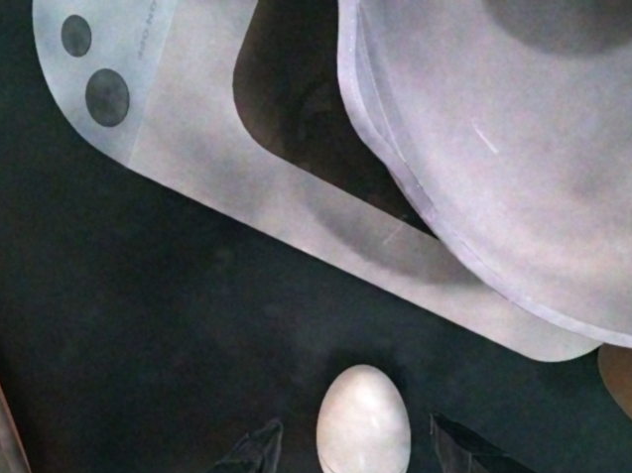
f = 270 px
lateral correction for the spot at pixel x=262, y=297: Left
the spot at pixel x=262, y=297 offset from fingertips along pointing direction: 12mm
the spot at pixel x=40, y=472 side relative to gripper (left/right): Left
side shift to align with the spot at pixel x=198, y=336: Left 68mm
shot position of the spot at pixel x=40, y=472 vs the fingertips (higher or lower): Lower
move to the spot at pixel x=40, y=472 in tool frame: Left 161mm, down 52mm, forward 21mm
